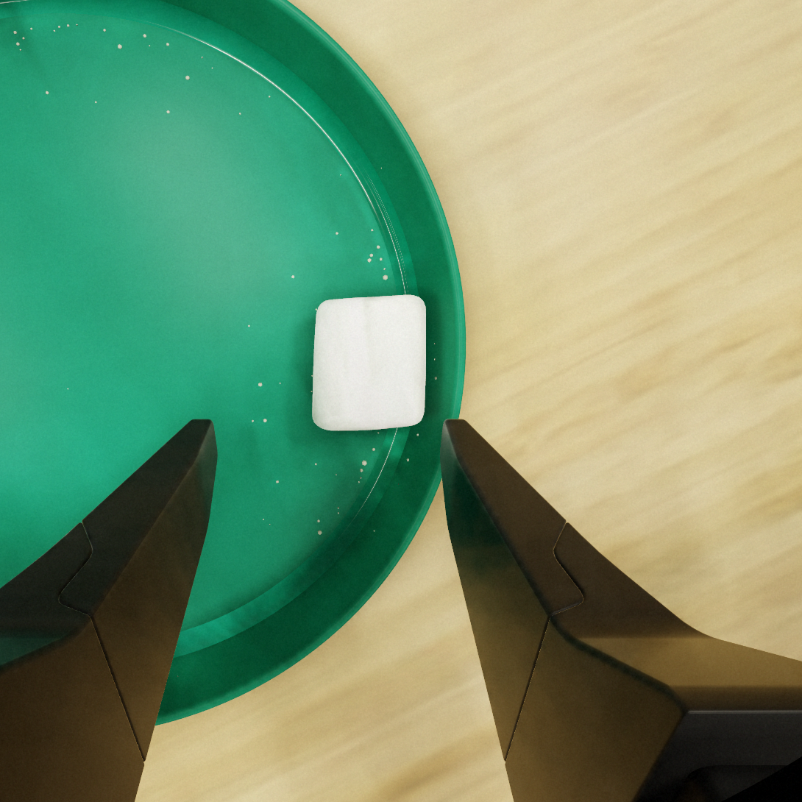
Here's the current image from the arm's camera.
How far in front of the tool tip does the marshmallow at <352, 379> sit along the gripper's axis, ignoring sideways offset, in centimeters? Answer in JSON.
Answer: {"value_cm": 1.4}
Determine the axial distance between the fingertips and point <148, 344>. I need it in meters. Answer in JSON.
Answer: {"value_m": 0.035}
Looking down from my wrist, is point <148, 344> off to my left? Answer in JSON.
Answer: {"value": true}
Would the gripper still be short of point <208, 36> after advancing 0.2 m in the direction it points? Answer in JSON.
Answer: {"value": false}
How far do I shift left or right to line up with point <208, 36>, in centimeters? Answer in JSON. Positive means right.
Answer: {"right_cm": -2.9}
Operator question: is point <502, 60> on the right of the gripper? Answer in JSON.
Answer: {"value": true}
